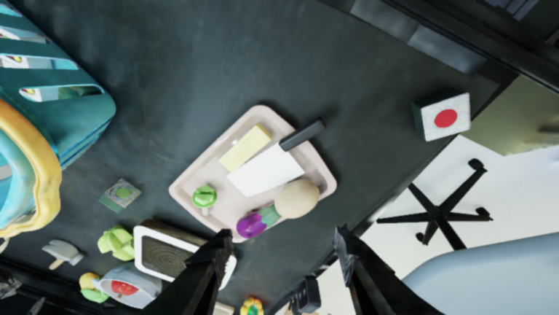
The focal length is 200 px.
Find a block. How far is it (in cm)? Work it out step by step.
Pixel: (445, 117)
Opposite edges: (437, 92), (449, 134)
Size in pixels = √((449 − 437)² + (134 − 92)²) = 44 px
Actual size ≈ 4.2 cm
Distance from the camera = focal length × actual size / size in pixels = 200 × 4.2 / 44 = 19.1 cm
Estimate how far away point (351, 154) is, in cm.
24.5
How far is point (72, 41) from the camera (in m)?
0.23
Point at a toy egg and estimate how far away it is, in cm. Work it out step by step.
Pixel: (301, 202)
Opposite edges: (275, 209), (317, 188)
Size in pixels = √((317 − 275)² + (209 − 188)²) = 47 px
Actual size ≈ 6.0 cm
Distance from the camera = focal length × actual size / size in pixels = 200 × 6.0 / 47 = 25.5 cm
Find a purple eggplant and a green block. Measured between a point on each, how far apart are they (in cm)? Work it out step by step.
Purple eggplant: at (250, 222), depth ≈ 29.0 cm
Green block: at (110, 198), depth ≈ 29.8 cm
Gap in the image plane ≈ 21.2 cm
Depth gap = 29.8 − 29.0 = 0.8 cm
Total distance = √(gap in the image plane² + depth gap²) = √(21.2² + 0.8²) = 21.2 cm
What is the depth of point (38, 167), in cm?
15.0
